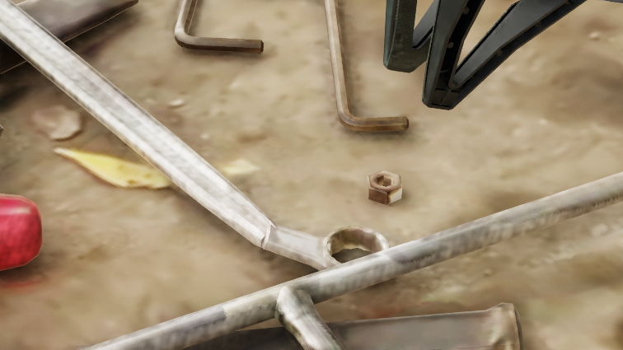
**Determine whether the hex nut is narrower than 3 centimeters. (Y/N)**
Y.

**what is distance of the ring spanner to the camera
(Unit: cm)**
That's 101.4 centimeters.

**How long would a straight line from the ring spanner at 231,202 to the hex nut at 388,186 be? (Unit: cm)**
Around 6.7 centimeters.

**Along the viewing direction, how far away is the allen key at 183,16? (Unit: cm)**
113.0 centimeters from the camera.

